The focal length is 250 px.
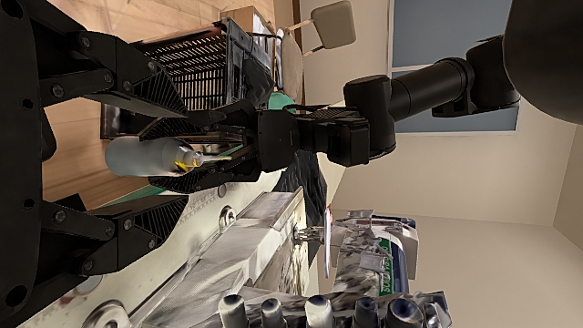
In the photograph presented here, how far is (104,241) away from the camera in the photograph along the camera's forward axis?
0.107 metres

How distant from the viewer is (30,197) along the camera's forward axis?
0.063 meters

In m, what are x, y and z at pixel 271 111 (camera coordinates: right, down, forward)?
(-0.024, -0.061, 0.297)

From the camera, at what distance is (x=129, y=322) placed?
28.2 centimetres

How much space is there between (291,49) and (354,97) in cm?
132.4

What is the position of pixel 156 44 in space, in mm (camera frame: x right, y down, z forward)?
(-460, -408, 861)

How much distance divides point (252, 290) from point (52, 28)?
13.03 inches

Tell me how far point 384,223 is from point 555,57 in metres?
0.421

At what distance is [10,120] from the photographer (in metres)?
0.058

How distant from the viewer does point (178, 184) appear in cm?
27.1

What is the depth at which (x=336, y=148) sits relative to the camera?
285 millimetres

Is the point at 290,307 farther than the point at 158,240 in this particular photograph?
Yes

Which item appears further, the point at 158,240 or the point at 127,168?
the point at 127,168

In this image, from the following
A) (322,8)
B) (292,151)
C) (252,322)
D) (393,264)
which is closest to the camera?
(252,322)

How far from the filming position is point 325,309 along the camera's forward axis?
215 mm

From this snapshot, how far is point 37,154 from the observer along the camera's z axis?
64 millimetres

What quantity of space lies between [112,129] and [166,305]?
85.9cm
